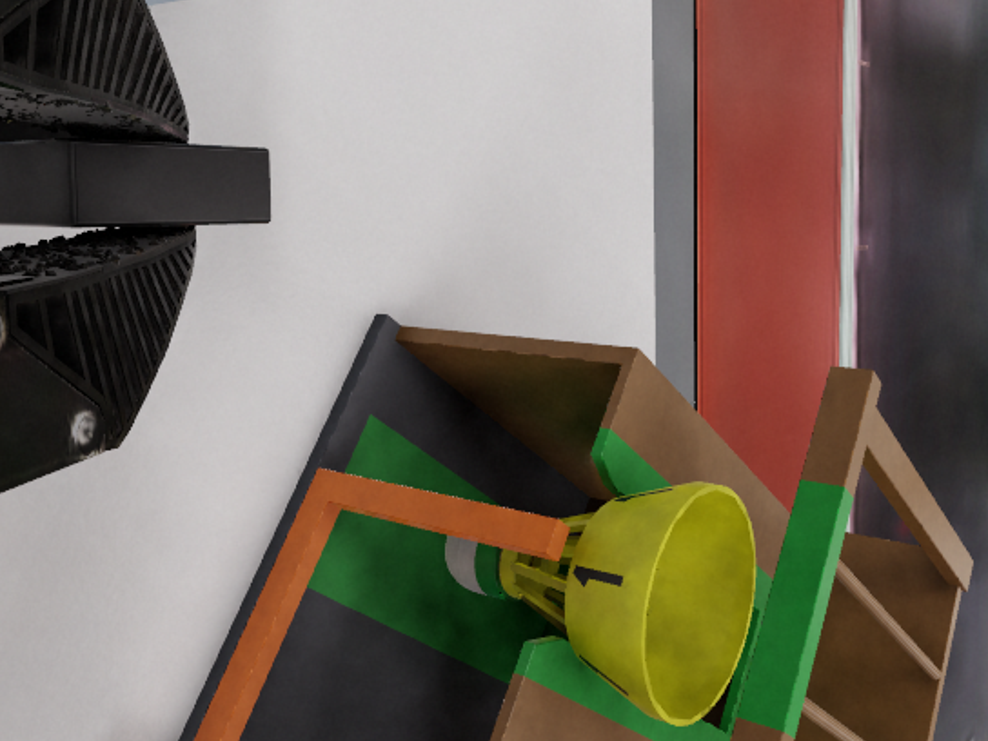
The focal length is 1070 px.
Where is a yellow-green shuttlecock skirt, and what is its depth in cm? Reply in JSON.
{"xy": [622, 612], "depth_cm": 27.7}
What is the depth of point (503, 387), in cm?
38.3
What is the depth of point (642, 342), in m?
0.528
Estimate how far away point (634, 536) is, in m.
0.286
